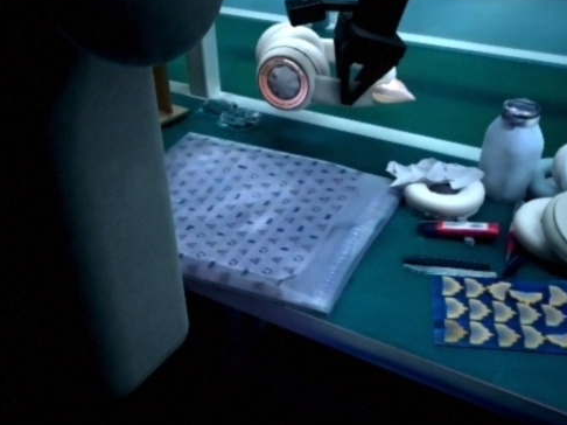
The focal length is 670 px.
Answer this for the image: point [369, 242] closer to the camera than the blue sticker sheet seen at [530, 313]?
no
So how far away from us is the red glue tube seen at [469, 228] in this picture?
74.3 centimetres
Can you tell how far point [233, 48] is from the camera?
133.3 centimetres
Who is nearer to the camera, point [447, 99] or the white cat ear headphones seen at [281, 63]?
the white cat ear headphones seen at [281, 63]
